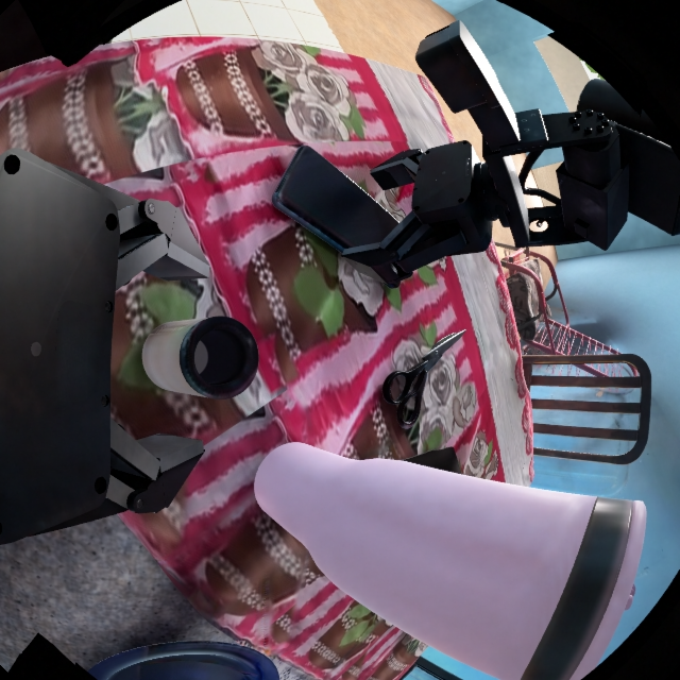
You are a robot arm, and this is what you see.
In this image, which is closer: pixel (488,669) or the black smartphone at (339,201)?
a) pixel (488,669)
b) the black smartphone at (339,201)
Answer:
a) pixel (488,669)
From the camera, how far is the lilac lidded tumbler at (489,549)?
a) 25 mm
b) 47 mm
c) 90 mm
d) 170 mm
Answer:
c) 90 mm
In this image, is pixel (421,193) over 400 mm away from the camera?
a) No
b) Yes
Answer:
a) No
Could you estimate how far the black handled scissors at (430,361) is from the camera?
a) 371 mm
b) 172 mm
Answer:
a) 371 mm
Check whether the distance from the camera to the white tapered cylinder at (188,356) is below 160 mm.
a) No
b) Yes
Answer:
b) Yes
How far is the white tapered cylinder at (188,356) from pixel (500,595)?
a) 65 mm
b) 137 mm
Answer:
b) 137 mm
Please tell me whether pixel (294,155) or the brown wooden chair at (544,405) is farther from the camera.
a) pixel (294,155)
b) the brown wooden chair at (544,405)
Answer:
b) the brown wooden chair at (544,405)
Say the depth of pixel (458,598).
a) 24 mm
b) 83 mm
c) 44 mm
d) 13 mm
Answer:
b) 83 mm
